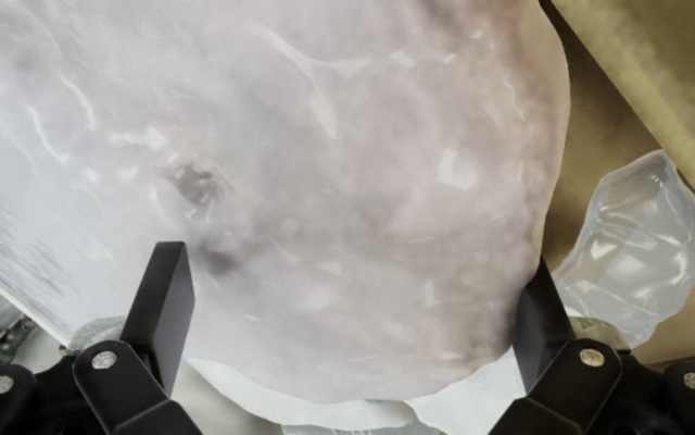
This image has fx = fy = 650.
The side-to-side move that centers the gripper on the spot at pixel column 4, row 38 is 83 millimetres to the left.
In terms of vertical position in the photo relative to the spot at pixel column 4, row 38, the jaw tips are further down.
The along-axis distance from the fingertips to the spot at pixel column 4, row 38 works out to 8 millimetres.
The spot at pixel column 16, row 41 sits 159 millimetres from the camera.
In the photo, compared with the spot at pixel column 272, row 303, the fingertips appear higher.
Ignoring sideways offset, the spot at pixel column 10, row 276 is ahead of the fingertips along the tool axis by 36 millimetres.
